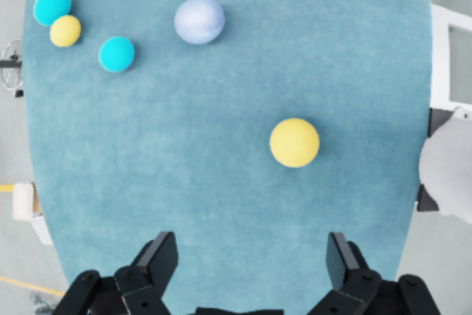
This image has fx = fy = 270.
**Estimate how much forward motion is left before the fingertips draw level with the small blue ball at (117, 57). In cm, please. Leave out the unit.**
19.2

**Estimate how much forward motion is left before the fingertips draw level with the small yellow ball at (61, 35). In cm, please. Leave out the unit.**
19.0

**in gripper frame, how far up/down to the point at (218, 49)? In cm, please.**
14.8 up

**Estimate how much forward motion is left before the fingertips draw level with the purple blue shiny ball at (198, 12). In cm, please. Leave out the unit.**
17.6

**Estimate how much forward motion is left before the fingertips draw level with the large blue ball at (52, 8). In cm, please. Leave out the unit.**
18.2

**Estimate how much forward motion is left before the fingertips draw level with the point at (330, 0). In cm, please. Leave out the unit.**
24.1

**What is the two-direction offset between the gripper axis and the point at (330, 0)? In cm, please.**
9.4 right / 22.4 up

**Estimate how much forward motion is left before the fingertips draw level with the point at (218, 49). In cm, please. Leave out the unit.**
23.8

